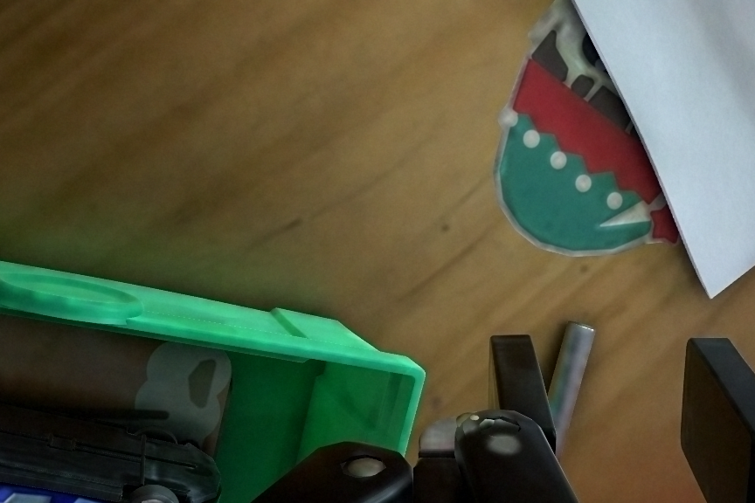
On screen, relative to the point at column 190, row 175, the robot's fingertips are lower.
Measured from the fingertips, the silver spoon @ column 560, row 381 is 9.9 cm away.
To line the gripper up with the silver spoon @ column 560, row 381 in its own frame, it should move 0.4 cm to the right and 4.0 cm down.
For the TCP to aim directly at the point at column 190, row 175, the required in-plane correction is 9.2 cm to the left and 2.1 cm up.
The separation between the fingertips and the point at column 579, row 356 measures 10.0 cm.
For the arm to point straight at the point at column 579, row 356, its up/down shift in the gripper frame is 3.4 cm down.
